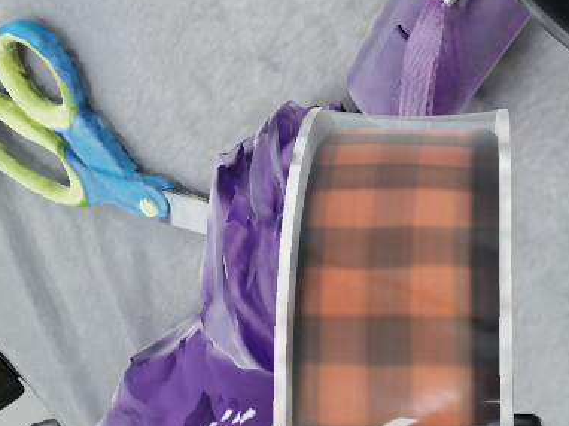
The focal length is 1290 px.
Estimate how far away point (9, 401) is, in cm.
133.3
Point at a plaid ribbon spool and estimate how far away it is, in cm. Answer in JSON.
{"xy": [429, 197], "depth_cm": 16.1}
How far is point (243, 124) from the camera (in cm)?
49.2
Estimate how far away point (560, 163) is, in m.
0.41
